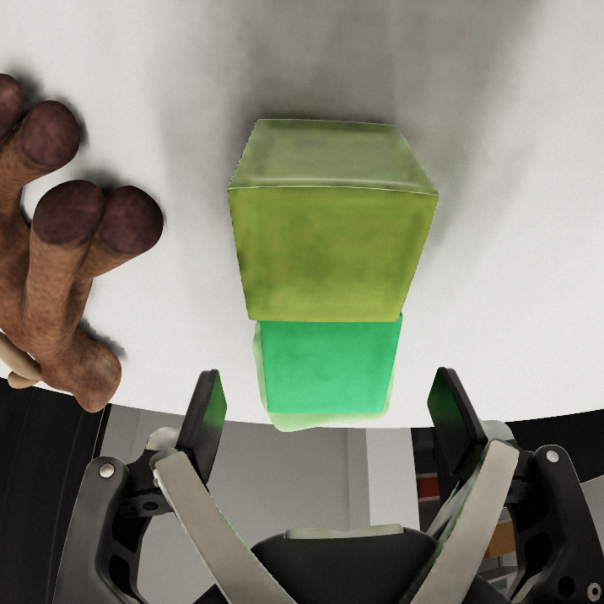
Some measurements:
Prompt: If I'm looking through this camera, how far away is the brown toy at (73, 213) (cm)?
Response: Approximately 10.7 cm

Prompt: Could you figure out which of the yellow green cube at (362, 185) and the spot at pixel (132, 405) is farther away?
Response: The spot at pixel (132, 405)

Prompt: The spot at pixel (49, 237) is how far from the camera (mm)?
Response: Approximately 103 mm

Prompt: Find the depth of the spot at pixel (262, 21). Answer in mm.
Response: Approximately 84 mm

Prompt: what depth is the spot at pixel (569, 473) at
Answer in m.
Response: Approximately 0.070 m

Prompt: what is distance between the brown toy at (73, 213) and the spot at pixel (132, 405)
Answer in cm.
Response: Approximately 30.9 cm

